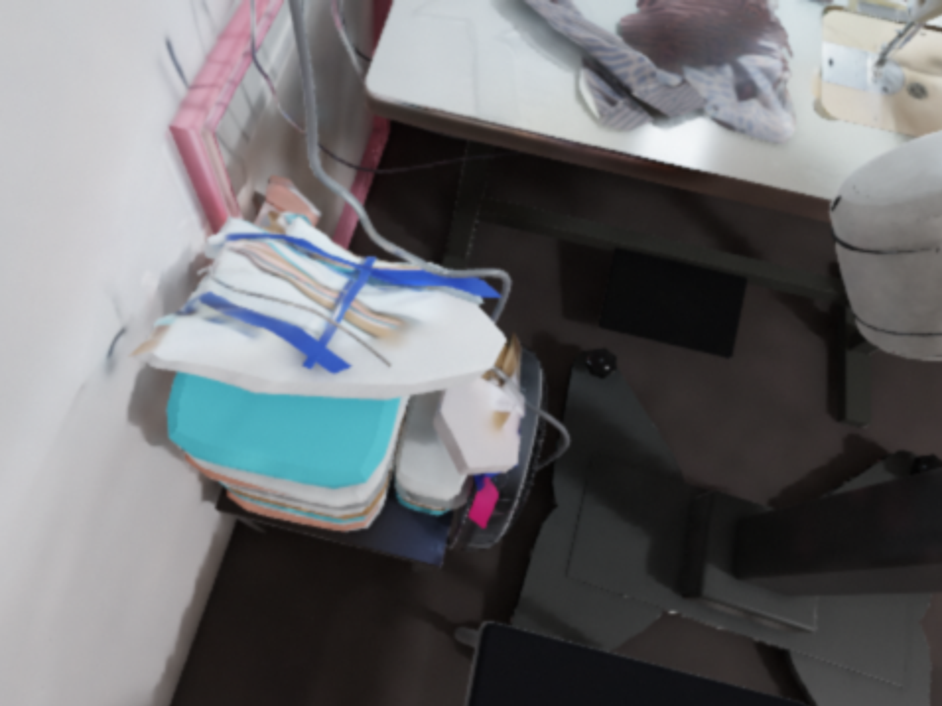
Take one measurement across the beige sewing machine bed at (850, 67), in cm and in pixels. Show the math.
Physical size ≈ 5.6 cm
Endpoints: (822, 61), (868, 71)
Size in the image = √((868 - 822)² + (71 - 61)²) = 47 px
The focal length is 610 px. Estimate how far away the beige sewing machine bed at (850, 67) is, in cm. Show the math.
Distance = focal length × physical size / size in the image = 610 × 5.6 / 47 = 72.7 cm
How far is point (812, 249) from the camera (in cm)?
152.5
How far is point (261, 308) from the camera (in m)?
0.577
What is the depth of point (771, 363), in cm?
141.5
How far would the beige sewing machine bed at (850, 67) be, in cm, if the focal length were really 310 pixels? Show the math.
Distance = focal length × physical size / size in the image = 310 × 5.6 / 47 = 36.9 cm
